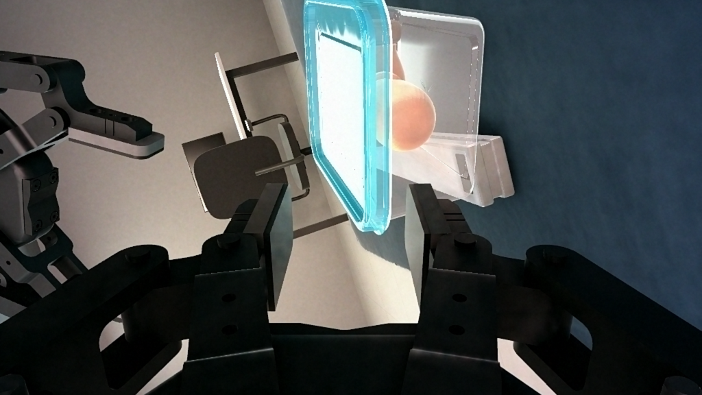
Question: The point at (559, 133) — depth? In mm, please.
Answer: Approximately 211 millimetres.

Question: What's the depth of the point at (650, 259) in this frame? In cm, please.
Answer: Approximately 18.4 centimetres.

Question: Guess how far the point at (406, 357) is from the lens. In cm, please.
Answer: Approximately 8.3 centimetres.

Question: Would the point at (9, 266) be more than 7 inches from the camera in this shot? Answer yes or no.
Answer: Yes.

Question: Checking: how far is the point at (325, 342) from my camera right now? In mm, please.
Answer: Approximately 87 millimetres.

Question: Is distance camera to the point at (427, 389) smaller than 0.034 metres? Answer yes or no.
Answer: No.

